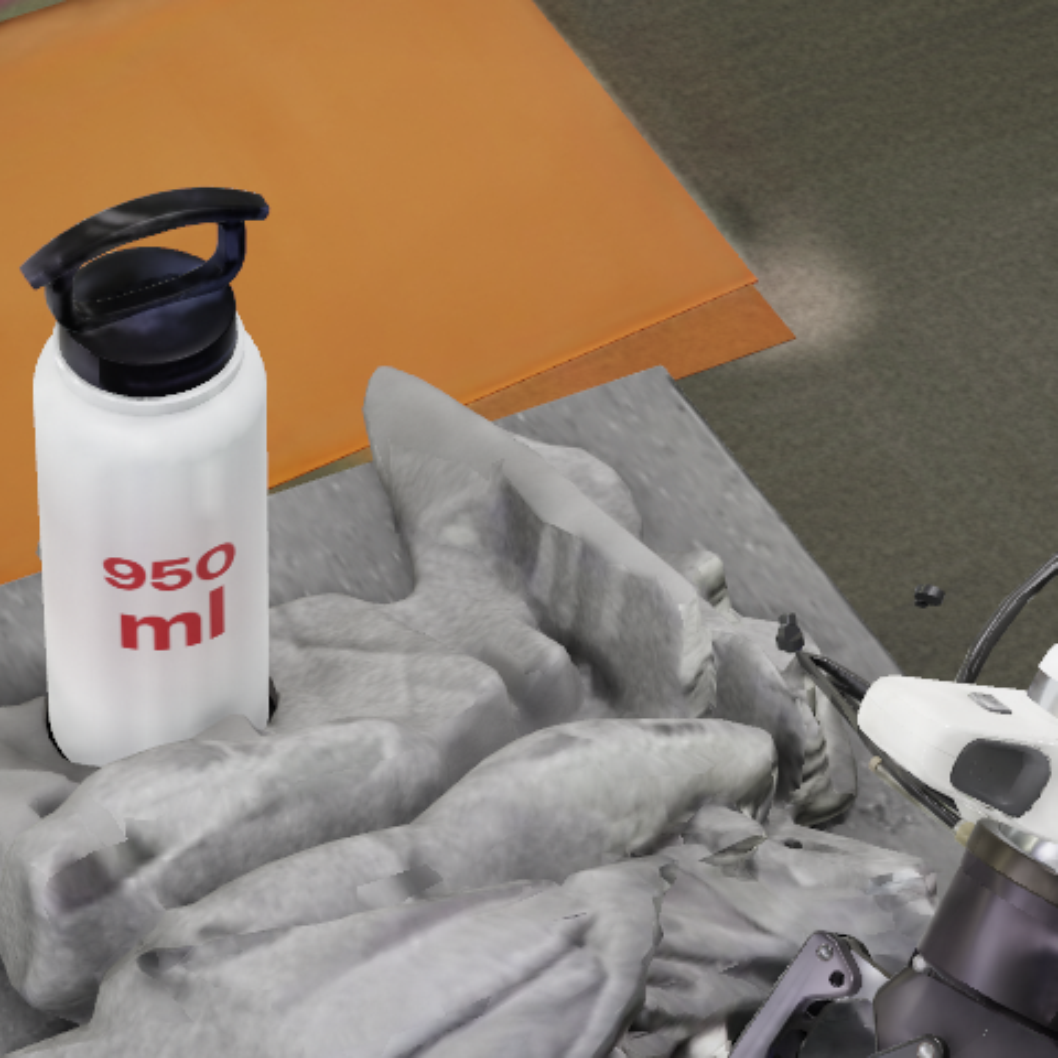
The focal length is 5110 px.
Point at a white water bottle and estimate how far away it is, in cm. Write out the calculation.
Pixel: (126, 486)
Endpoints: (41, 546), (266, 535)
Apparent size = √((266 - 41)² + (546 - 535)²) = 225 px
True size ≈ 8.9 cm
Distance from the camera = focal length × true size / apparent size = 5110 × 8.9 / 225 = 202.1 cm
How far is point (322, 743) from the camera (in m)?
1.999
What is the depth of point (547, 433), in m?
2.249
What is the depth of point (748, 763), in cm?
201.5
